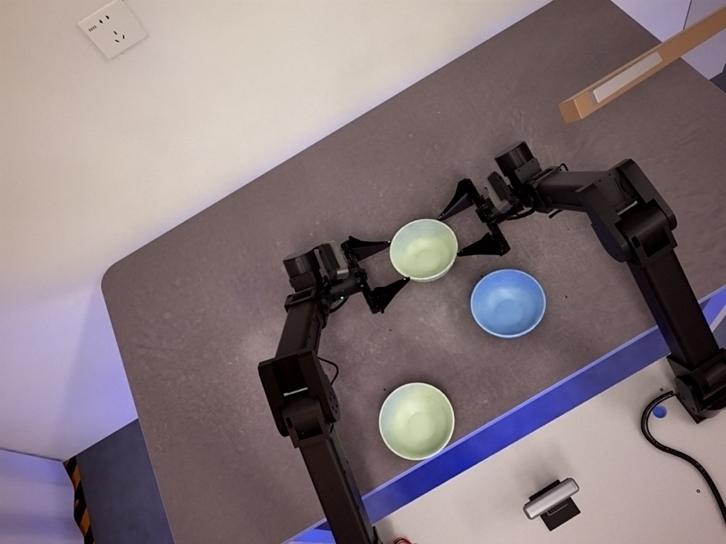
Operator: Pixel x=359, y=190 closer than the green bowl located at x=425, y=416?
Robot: No
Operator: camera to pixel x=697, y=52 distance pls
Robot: Measured from the camera, pixel x=697, y=52 is 1.92 meters away.
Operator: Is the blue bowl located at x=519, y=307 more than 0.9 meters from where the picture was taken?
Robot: Yes
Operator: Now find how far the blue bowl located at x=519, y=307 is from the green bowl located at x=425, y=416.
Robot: The real-world distance between the green bowl located at x=425, y=416 and the blue bowl located at x=519, y=307 is approximately 0.27 meters.
